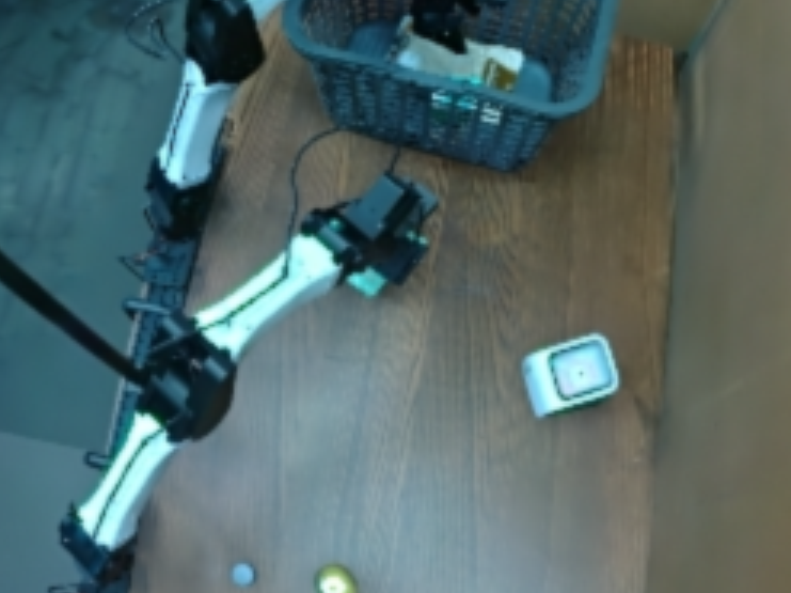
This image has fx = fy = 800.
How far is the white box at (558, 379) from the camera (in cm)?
113.3
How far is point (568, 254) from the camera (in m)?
1.249
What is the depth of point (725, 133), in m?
1.102
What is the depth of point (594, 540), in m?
1.125
